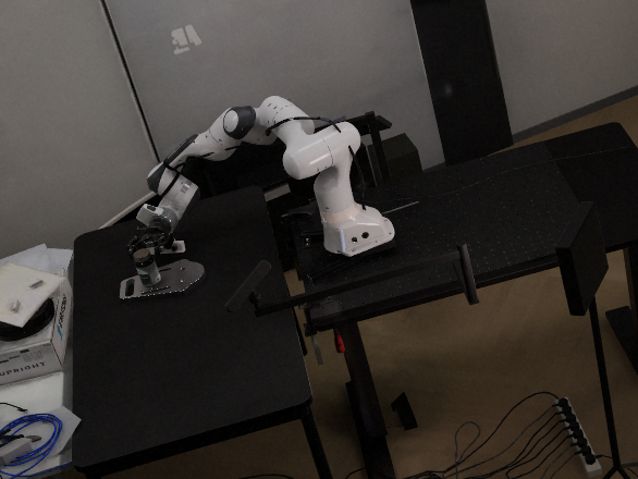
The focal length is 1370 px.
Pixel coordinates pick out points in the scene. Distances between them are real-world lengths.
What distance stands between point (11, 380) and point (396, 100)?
7.624 ft

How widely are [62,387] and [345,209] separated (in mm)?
1017

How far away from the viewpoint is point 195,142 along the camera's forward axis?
4461mm

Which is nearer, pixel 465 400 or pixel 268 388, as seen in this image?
pixel 268 388

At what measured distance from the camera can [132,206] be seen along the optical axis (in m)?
5.450

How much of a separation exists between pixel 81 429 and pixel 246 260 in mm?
851

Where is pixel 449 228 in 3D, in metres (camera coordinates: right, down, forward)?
(0.408, -0.036, 4.306)

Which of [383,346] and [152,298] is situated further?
[383,346]

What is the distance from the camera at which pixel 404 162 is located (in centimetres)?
572.6

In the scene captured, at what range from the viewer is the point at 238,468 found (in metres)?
4.794

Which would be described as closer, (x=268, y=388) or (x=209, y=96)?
(x=268, y=388)

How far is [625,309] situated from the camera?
16.258ft

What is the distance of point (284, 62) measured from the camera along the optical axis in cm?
566.1

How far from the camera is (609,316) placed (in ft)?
16.230

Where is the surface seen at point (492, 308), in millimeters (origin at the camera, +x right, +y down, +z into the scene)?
(660, 263, 5214)

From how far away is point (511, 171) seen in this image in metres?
4.496

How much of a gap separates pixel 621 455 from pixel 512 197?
2.955ft
